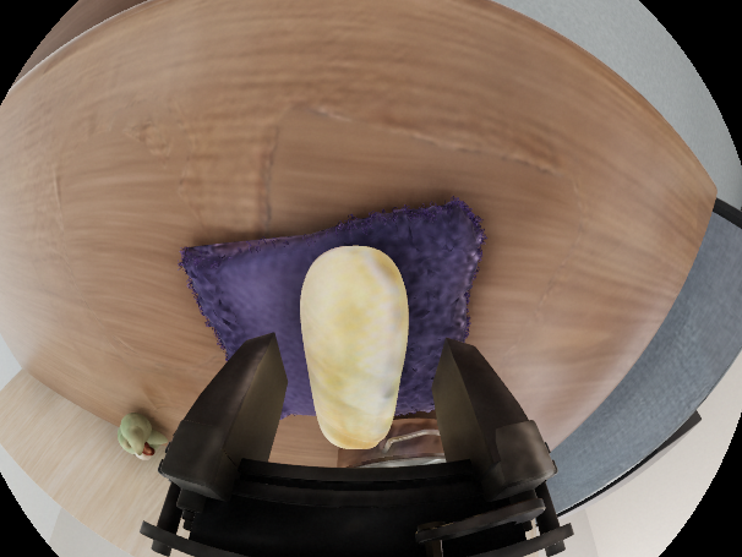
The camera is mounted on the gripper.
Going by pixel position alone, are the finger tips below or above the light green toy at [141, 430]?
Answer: Above.
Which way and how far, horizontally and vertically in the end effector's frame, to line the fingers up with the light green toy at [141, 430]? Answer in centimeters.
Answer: Left: 18.7 centimeters and down: 12.4 centimeters.
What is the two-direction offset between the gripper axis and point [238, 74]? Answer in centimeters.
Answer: Left: 3.8 centimeters and up: 9.2 centimeters.
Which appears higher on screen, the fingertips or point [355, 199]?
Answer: Point [355, 199].
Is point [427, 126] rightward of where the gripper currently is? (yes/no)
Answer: Yes.
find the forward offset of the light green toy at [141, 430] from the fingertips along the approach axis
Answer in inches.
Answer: Roughly 0.7 inches.
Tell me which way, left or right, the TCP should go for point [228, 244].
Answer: Left.
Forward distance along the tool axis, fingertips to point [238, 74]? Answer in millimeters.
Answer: Roughly 28 millimeters.
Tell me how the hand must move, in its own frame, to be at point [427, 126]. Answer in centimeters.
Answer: Right: 2.2 centimeters, up: 7.1 centimeters and forward: 2.8 centimeters.
